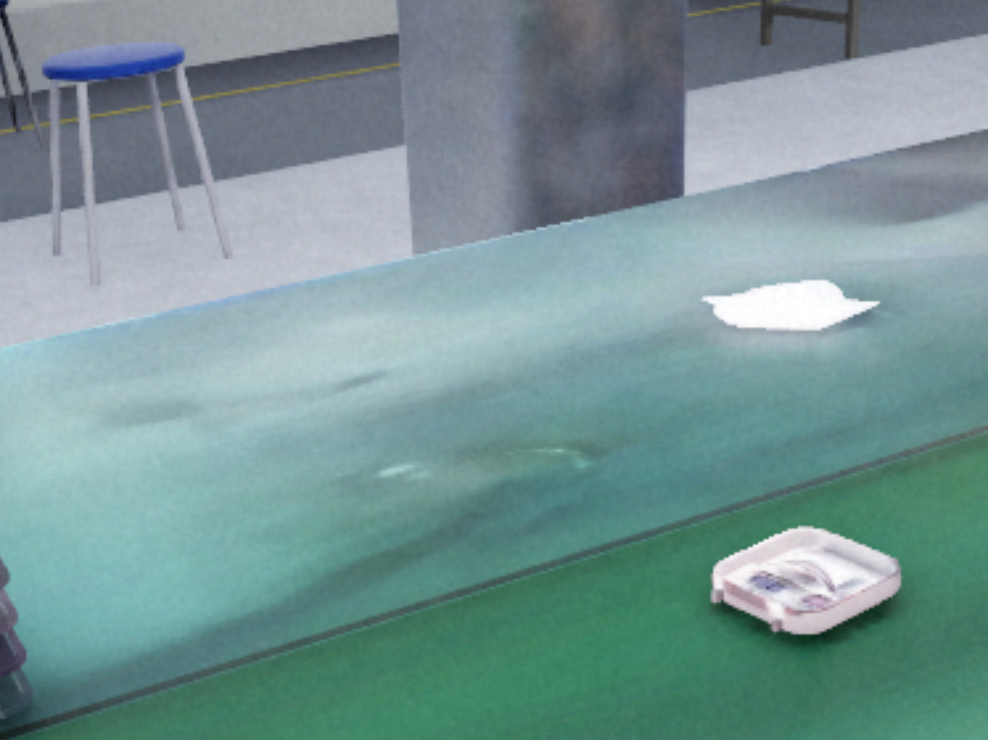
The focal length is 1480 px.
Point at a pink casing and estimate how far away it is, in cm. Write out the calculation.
Location: (796, 574)
Edges: (713, 581), (900, 581)
Apparent size = 900 - 713 = 187 px
True size ~ 5.2 cm
Depth = focal length * true size / apparent size = 1480 * 5.2 / 187 = 41.2 cm
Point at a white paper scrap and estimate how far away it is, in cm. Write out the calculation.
Location: (812, 299)
Edges: (716, 305), (874, 305)
Apparent size = 874 - 716 = 158 px
True size ~ 6.6 cm
Depth = focal length * true size / apparent size = 1480 * 6.6 / 158 = 61.8 cm
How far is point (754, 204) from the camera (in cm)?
82.1
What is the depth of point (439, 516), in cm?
50.5
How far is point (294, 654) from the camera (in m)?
0.432
